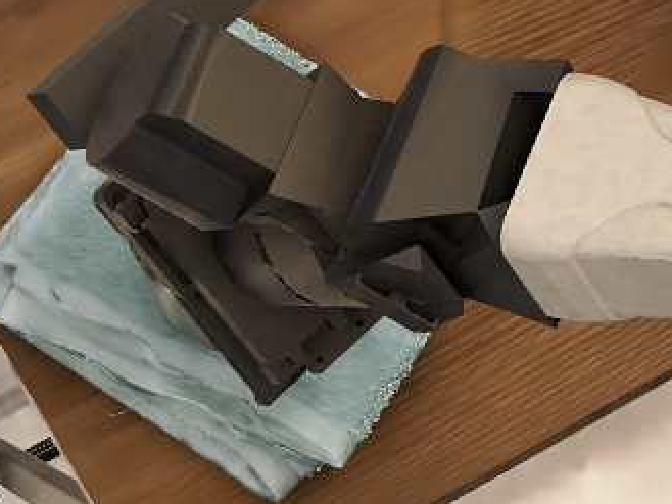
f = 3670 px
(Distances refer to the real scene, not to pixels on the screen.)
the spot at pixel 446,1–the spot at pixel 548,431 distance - 0.20m
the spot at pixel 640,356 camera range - 1.54m
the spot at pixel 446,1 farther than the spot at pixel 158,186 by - 0.40m
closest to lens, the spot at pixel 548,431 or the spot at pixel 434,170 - The spot at pixel 434,170
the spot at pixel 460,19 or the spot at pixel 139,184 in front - The spot at pixel 139,184
